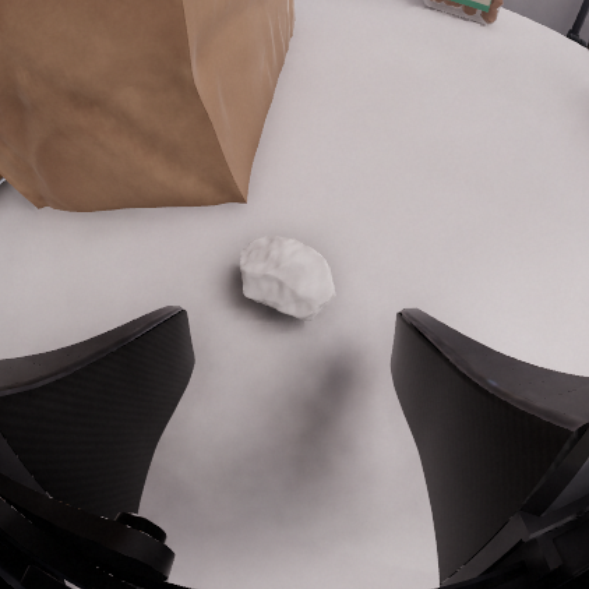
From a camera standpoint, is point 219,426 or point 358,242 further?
point 358,242

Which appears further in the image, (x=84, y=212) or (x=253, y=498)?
(x=84, y=212)

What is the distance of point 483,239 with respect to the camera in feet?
0.414

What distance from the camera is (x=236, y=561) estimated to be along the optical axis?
0.298 feet

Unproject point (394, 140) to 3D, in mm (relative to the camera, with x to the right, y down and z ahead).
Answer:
(53, -81, 148)

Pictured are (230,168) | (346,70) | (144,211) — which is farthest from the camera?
(346,70)

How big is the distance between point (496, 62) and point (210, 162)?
25.7 centimetres

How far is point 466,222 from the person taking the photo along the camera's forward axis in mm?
129

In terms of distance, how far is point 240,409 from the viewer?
111 mm

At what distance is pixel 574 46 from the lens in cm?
20.3

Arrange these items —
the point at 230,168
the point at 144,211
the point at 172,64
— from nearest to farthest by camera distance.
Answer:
the point at 172,64
the point at 230,168
the point at 144,211

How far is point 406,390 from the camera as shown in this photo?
0.078m

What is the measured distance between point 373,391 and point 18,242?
20.9 centimetres

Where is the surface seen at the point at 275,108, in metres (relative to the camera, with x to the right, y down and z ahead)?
(-0.012, -0.107, 0.162)

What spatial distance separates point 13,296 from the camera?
0.132m

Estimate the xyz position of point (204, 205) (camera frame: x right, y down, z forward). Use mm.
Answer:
(-43, -40, 141)

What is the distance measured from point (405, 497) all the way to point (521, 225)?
133 millimetres

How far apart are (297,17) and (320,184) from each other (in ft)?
0.685

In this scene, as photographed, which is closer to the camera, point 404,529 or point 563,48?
point 404,529

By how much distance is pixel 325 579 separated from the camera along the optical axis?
8.6 cm

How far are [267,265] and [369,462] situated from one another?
7.8 centimetres

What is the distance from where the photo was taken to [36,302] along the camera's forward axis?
13.0 cm

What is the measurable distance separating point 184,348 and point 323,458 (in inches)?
2.39
